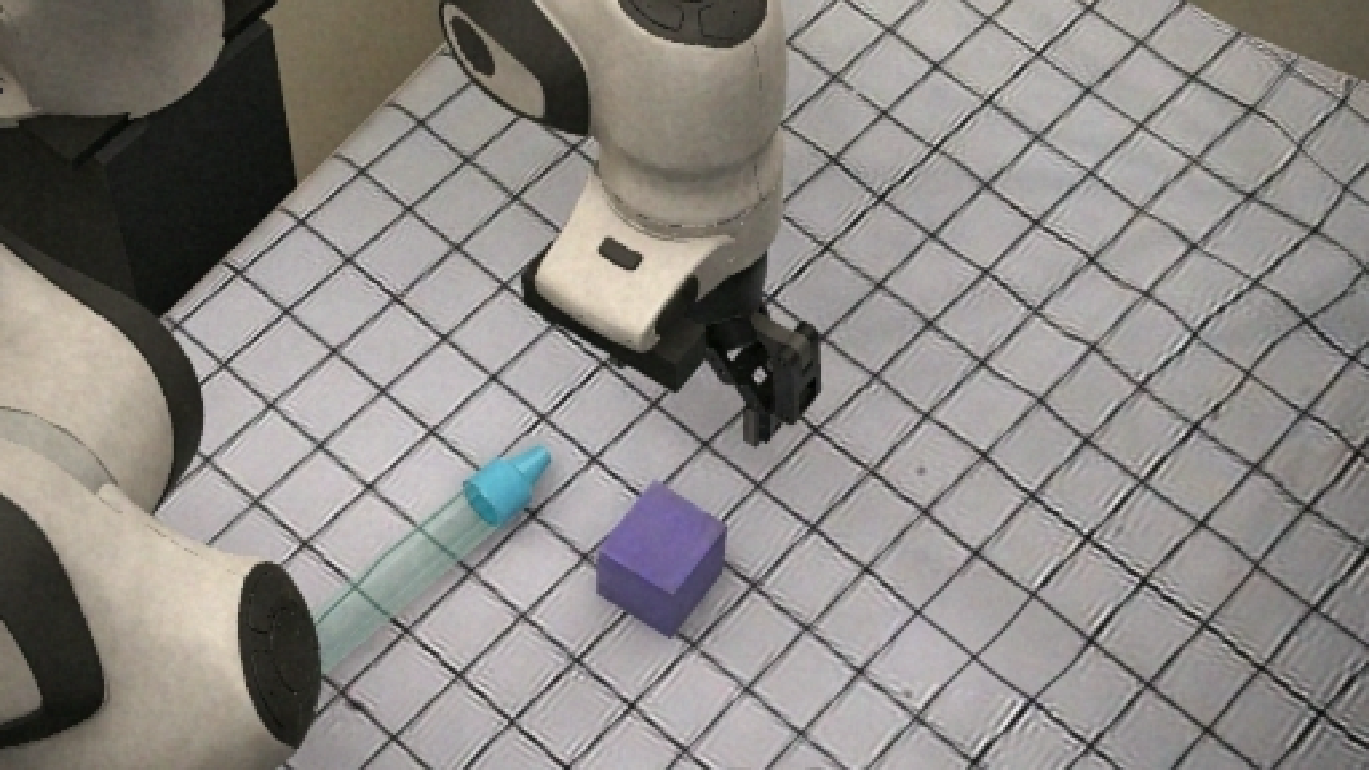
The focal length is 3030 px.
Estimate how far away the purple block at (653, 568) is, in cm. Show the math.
Real span ≈ 7.2 cm
Edge pixels: (625, 611), (696, 505)
Apparent span = √((696 - 625)² + (611 - 505)²) = 128 px
Depth = focal length · real span / apparent span = 3030 · 7.2 / 128 = 170.4 cm
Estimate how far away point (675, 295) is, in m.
1.40
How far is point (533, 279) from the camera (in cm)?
144.0
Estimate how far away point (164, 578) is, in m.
1.09
